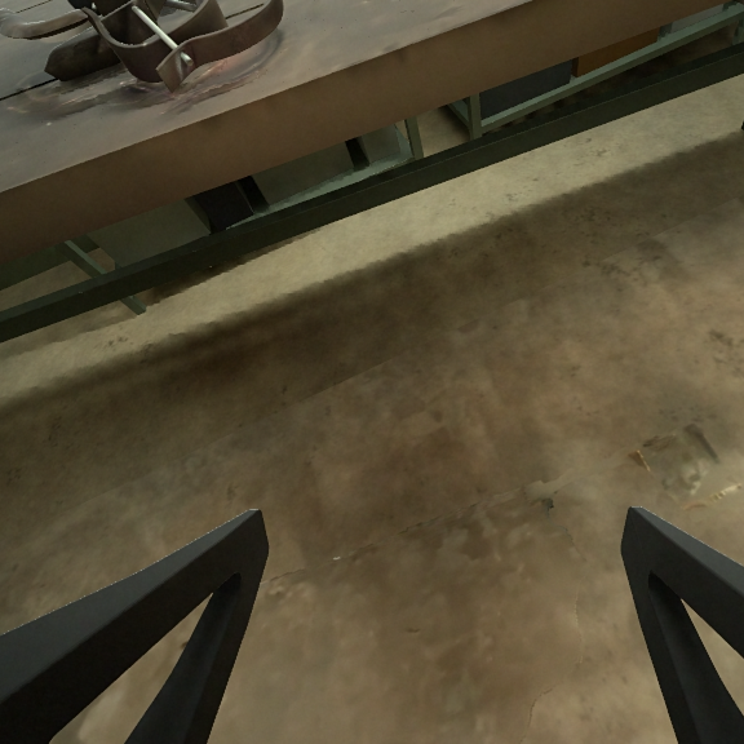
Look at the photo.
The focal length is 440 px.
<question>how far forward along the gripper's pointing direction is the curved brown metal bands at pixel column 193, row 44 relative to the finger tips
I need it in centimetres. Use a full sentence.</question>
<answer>To be level with the curved brown metal bands at pixel column 193, row 44, the gripper must still advance 25.5 cm.</answer>
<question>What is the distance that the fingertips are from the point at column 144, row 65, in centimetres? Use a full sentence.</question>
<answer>Right now, the point at column 144, row 65 is 37.2 cm from the gripper tips.</answer>
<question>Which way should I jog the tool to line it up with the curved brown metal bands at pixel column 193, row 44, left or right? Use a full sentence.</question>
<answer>To grasp the curved brown metal bands at pixel column 193, row 44, the jaws have to slide left.</answer>
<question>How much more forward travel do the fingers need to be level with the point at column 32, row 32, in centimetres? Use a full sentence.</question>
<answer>The approach-axis offset between the TCP and the point at column 32, row 32 is 27.2 cm.</answer>
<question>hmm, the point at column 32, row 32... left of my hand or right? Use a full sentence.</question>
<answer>Aligning the TCP with the point at column 32, row 32 requires a shift to the left.</answer>
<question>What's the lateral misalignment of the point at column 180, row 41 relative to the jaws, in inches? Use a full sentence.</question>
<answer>The off-center distance of the point at column 180, row 41 from the gripper centerline is 7.3 in left.</answer>
